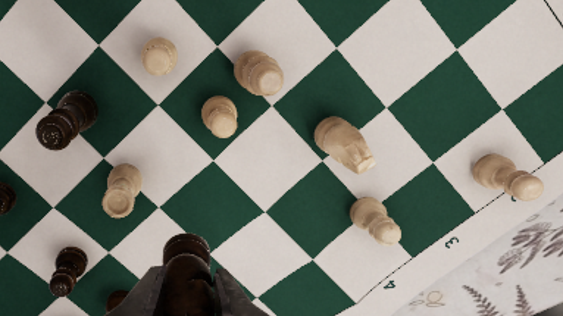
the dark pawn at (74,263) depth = 0.198 m
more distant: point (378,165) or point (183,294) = Point (378,165)
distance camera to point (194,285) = 0.129 m
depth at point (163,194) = 0.210 m
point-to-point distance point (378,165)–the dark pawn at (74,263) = 0.157 m
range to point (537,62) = 0.231 m
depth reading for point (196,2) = 0.187 m
